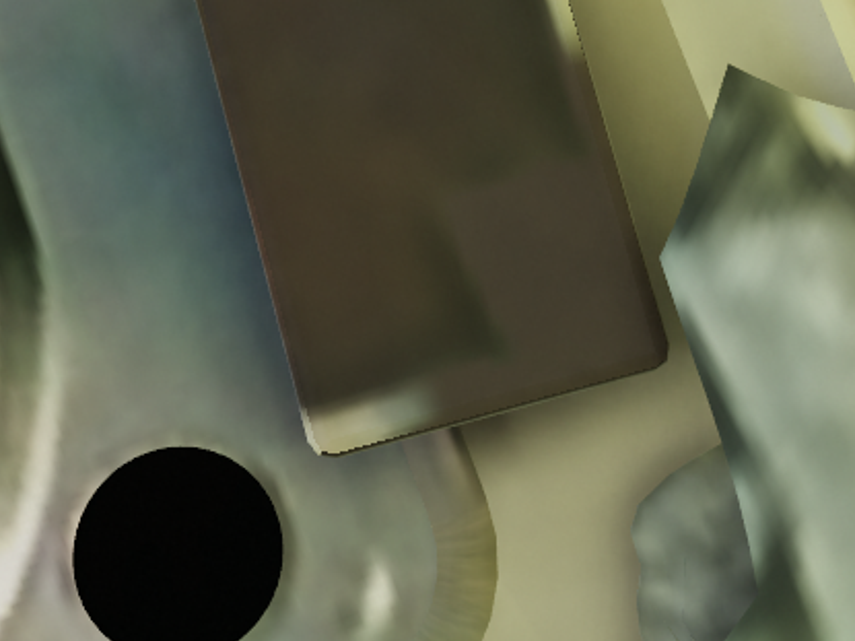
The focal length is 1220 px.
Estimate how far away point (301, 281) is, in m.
0.21
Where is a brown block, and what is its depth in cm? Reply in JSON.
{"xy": [365, 116], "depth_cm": 21.5}
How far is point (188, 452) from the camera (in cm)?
23.0
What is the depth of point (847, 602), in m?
0.20
